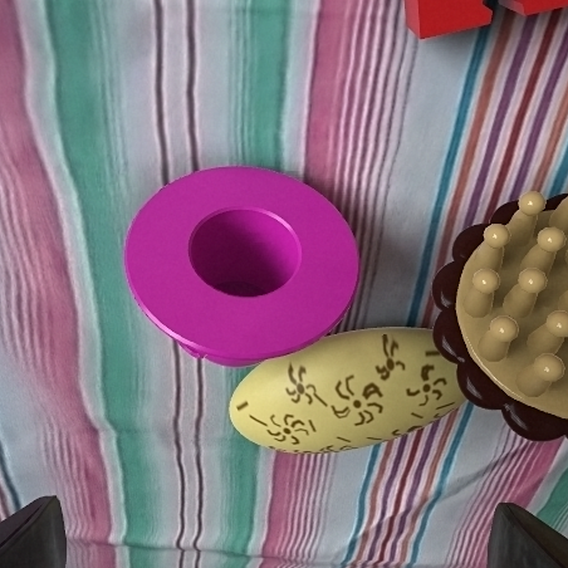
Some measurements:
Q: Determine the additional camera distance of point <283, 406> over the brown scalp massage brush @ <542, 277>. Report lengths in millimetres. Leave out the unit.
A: 47
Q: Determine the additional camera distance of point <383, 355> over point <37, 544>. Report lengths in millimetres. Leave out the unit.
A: 76
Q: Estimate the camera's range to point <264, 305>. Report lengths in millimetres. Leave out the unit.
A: 122
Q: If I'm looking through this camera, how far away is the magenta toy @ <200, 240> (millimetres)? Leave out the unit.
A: 137
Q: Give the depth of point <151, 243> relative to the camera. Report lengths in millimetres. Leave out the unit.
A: 127
